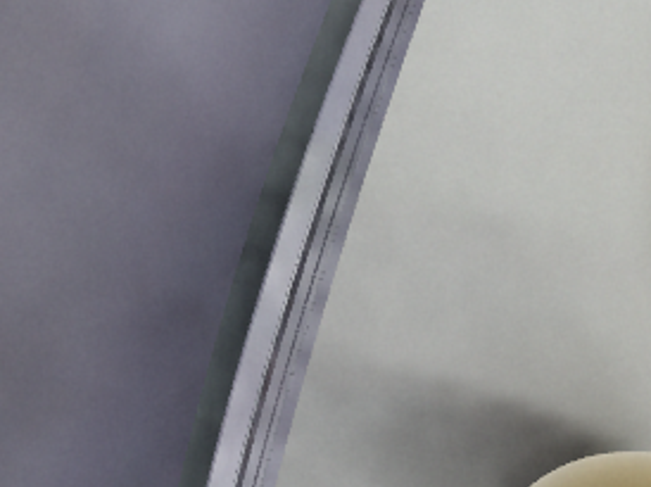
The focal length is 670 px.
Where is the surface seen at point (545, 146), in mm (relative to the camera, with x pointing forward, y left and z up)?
(189, -65, 29)

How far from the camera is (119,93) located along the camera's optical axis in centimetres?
15.4

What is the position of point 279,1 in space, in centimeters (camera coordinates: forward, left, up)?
(22.2, 1.8, 8.3)

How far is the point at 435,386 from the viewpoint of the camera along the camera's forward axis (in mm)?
190

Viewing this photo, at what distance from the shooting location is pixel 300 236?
22.6 centimetres

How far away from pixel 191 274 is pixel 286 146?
7.1 centimetres

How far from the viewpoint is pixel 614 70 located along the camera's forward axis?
18.7 cm

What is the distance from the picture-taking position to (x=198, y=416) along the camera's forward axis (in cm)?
26.3

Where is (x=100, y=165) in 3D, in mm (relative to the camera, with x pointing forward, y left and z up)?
(156, 55, 18)

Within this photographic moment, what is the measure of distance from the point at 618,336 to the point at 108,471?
0.533ft

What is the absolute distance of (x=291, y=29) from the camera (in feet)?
0.79

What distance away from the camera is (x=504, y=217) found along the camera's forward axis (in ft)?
0.62

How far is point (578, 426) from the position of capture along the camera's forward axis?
179 mm

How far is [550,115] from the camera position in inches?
7.48

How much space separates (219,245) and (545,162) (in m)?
0.12
